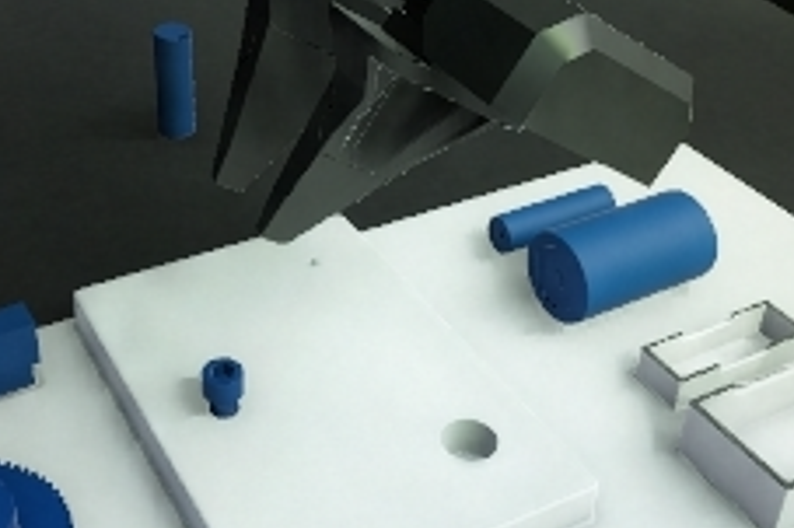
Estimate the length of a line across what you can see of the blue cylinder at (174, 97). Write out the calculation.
Actual size ≈ 5.2 cm
Opposite edges: (171, 24), (176, 139)
Size in the image = √((176 - 171)² + (139 - 24)²) = 115 px
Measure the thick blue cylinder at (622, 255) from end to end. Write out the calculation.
Actual size ≈ 6.5 cm
Opposite edges: (531, 286), (712, 226)
Size in the image = √((712 - 531)² + (286 - 226)²) = 191 px
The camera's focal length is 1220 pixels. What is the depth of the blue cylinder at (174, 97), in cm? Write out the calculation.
Distance = focal length × actual size / size in the image = 1220 × 5.2 / 115 = 55.2 cm
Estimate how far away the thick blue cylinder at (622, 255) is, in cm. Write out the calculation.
Distance = focal length × actual size / size in the image = 1220 × 6.5 / 191 = 41.5 cm
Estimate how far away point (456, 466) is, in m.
0.346
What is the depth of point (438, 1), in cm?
28.1
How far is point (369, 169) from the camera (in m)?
0.339
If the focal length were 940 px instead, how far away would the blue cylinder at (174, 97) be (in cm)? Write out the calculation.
Distance = focal length × actual size / size in the image = 940 × 5.2 / 115 = 42.5 cm
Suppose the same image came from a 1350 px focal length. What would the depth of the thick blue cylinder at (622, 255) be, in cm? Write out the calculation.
Distance = focal length × actual size / size in the image = 1350 × 6.5 / 191 = 45.9 cm
